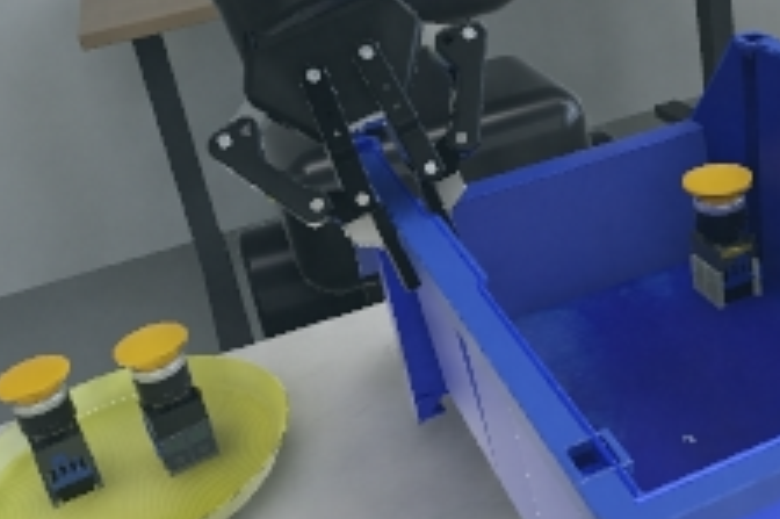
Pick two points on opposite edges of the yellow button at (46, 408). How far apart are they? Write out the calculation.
Actual span ≈ 8.1 cm
Edge pixels: (23, 362), (87, 491)
Span in pixels = √((87 - 23)² + (491 - 362)²) = 144 px
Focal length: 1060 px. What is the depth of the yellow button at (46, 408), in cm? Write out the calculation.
Depth = focal length × actual span / span in pixels = 1060 × 8.1 / 144 = 59.6 cm
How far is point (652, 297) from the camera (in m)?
0.65
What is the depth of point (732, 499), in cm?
27.5
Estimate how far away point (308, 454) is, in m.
0.60
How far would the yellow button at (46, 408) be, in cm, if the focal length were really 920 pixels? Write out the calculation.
Depth = focal length × actual span / span in pixels = 920 × 8.1 / 144 = 51.8 cm
